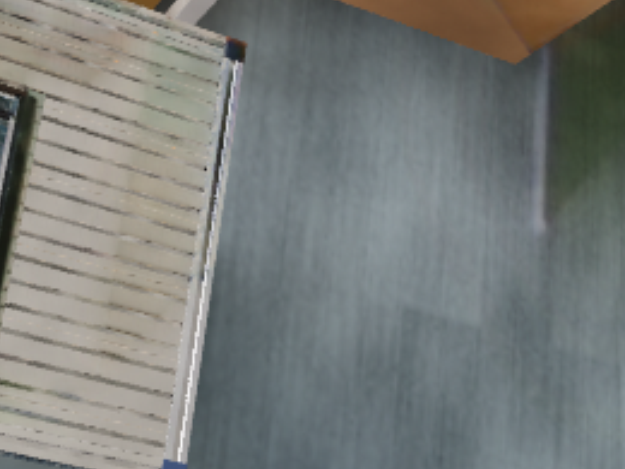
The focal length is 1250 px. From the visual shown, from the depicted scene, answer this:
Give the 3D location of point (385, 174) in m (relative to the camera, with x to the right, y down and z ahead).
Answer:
(0.193, -0.158, 3.368)

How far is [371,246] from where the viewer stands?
327.7 cm

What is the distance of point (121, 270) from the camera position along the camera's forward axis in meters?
1.99

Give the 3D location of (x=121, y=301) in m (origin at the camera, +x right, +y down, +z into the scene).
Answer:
(-0.305, 0.107, 1.969)

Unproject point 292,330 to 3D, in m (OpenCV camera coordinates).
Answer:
(-0.051, 0.239, 3.084)

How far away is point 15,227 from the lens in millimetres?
1738

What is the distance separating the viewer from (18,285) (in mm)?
1894

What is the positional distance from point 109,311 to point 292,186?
1305mm

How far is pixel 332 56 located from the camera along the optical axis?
3.39m

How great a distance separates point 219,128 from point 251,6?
122.6cm

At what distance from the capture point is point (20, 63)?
2017mm

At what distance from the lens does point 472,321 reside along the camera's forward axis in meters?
3.37

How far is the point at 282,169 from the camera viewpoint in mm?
3208

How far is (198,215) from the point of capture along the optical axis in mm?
2082

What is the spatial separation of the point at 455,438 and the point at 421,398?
0.461 feet
